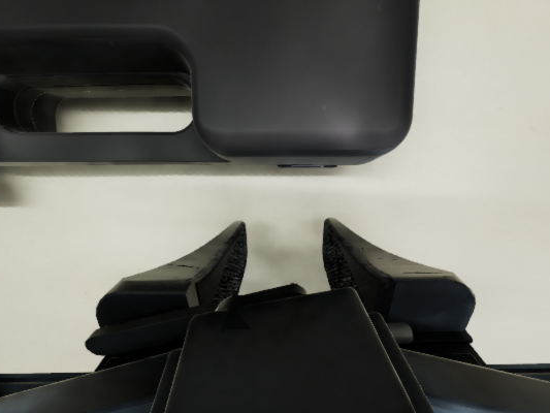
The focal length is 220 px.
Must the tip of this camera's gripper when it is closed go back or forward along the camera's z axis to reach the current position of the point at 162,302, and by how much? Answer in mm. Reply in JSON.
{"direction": "back", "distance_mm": 71}

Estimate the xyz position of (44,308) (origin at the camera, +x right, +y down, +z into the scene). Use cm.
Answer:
(-15.5, 6.9, 16.0)

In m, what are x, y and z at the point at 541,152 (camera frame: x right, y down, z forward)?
(0.159, -0.032, 0.126)

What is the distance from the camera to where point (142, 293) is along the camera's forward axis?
0.177 ft

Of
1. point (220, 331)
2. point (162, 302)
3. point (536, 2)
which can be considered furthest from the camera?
point (536, 2)

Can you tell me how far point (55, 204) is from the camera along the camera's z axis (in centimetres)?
15.1

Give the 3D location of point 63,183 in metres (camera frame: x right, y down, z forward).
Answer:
(-0.134, -0.015, 0.149)

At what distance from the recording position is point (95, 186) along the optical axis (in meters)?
0.15

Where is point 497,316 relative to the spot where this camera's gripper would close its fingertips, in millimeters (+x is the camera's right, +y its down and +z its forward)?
(139, 55, 13)

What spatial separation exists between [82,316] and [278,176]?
163mm

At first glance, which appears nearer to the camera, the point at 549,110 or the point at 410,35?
the point at 410,35

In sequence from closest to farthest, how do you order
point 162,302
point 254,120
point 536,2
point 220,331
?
1. point 220,331
2. point 162,302
3. point 254,120
4. point 536,2

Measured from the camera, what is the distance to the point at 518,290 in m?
0.14

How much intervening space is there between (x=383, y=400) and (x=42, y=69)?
154 millimetres

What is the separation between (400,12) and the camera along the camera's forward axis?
0.07 metres

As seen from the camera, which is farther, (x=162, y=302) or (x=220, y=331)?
(x=162, y=302)

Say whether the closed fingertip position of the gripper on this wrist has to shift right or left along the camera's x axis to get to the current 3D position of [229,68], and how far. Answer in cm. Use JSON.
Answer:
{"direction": "left", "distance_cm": 2.2}

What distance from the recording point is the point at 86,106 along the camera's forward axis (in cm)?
14.3

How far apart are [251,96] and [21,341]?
0.23 metres

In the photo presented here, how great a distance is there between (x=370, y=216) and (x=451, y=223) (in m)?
0.05

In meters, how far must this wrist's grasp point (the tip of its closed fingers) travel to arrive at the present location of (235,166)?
0.05

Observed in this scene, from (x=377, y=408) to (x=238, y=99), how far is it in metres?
0.08

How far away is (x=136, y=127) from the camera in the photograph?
0.14 m

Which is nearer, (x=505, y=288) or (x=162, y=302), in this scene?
(x=162, y=302)

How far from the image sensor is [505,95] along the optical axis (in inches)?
4.90

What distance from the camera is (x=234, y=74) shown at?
0.08 m
